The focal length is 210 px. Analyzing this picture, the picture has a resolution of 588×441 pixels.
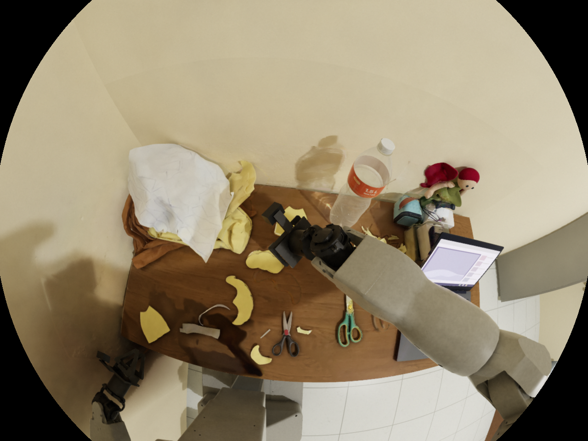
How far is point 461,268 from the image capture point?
1.611 ft

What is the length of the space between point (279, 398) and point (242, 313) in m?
0.649

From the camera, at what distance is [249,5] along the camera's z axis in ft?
0.620

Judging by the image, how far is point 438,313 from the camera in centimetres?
20.4

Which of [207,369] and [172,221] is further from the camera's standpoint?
[207,369]

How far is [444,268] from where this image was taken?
1.627 ft

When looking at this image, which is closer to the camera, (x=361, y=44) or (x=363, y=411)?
(x=361, y=44)

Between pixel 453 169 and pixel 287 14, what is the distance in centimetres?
54.7

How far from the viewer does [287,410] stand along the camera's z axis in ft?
2.075

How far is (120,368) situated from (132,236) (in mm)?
368

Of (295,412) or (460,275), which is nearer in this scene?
(460,275)

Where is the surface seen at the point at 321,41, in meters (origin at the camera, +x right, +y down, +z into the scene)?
(0.046, -0.297, 0.248)

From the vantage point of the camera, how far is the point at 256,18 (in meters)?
0.212

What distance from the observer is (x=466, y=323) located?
0.582 feet

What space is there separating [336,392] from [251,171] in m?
1.315

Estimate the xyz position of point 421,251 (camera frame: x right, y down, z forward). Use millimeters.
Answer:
(392, 96, 543)

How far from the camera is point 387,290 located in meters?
0.249
